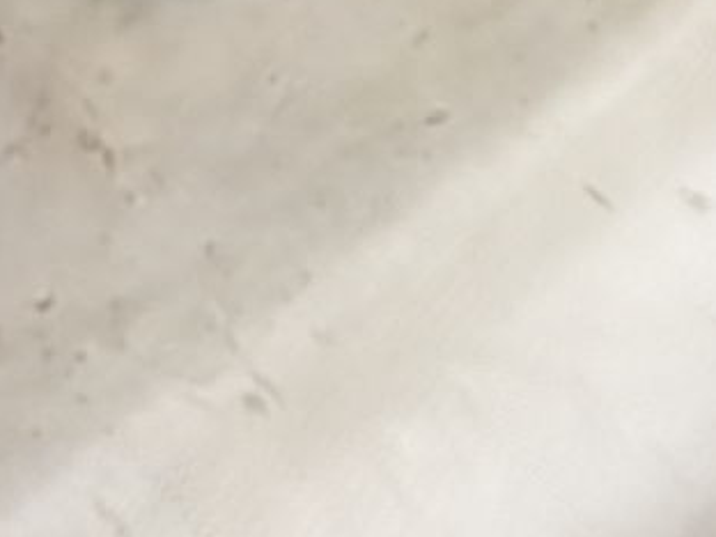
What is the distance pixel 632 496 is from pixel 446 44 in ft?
0.474

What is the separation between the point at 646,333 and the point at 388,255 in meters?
0.082

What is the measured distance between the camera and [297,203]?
0.283 meters

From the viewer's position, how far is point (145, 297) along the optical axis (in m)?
0.276

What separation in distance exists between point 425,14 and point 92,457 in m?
0.142

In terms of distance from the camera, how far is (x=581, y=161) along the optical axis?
10.87 inches

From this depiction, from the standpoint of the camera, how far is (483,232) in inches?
10.77

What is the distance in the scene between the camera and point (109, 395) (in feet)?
0.901

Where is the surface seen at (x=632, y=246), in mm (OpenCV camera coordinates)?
(62, -5, 241)

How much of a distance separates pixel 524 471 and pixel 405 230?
9.2cm

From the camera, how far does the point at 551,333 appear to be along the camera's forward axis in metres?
0.233

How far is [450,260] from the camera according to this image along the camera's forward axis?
272mm

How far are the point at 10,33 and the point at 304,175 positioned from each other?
80 mm

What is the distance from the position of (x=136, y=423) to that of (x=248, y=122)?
80mm

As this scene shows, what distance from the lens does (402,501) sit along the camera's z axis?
21.8 centimetres

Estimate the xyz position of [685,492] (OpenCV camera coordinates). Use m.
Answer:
(0.057, 0.039, 0.187)

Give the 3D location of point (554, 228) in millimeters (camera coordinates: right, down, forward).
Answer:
(48, -10, 261)

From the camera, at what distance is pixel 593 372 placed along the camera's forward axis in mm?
218
